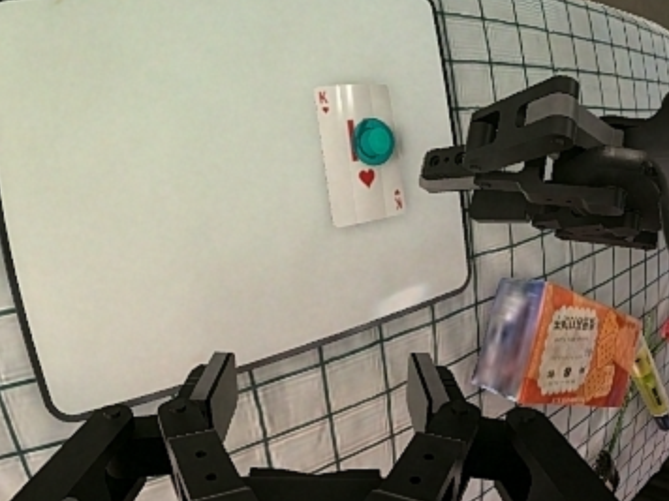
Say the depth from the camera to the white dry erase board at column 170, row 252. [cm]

The white dry erase board at column 170, row 252 sits about 25.1 centimetres away.

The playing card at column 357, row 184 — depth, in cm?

It's 30.4 centimetres away.

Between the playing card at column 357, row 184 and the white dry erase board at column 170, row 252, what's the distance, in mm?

Around 121 millimetres, point to point.

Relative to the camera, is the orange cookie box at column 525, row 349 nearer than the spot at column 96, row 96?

No.

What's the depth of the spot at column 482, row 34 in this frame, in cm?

Depth: 36.7 centimetres.

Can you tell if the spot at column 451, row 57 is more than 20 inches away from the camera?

No.

